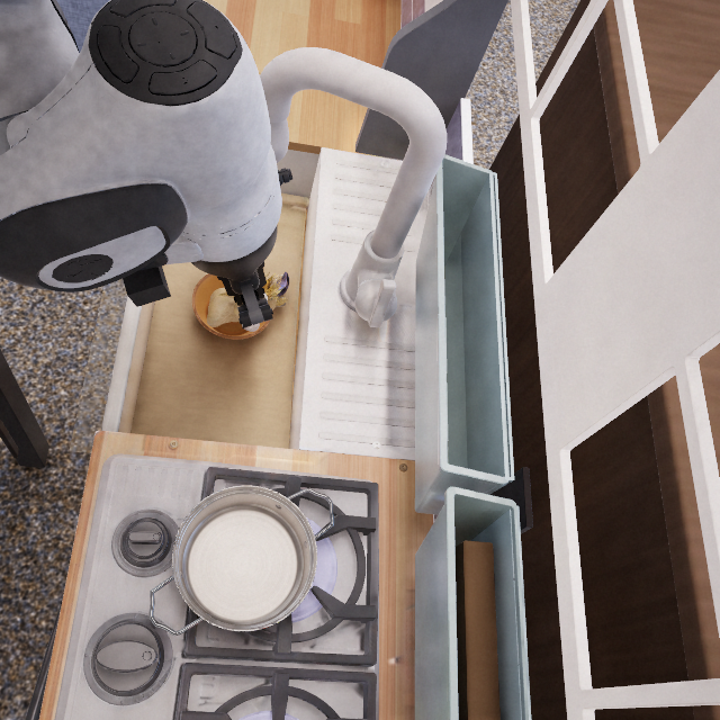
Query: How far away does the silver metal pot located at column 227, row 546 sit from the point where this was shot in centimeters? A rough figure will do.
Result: Approx. 55 centimeters.
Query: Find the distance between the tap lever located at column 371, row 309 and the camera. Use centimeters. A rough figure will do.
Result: Approx. 63 centimeters.
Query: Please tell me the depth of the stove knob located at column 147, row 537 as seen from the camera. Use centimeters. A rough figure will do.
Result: Approx. 54 centimeters.
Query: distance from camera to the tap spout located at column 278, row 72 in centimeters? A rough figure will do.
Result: Approx. 49 centimeters.
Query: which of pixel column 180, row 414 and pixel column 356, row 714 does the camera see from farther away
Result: Pixel column 180, row 414.
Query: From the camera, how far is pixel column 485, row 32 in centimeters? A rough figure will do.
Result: Approx. 63 centimeters.
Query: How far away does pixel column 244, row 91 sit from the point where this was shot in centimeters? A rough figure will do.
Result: Approx. 38 centimeters.
